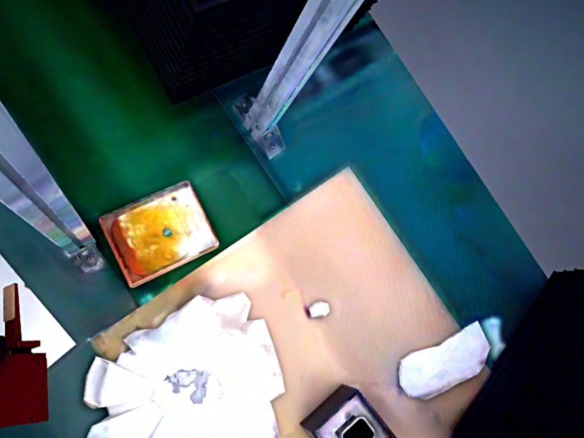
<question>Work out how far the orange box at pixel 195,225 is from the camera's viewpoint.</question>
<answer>about 93.4 centimetres</answer>
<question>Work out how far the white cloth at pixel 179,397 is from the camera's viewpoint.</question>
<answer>about 83.3 centimetres</answer>
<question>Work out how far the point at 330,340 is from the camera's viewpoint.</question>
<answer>about 95.7 centimetres</answer>
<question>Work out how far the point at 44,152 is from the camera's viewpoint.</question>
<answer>about 89.5 centimetres</answer>
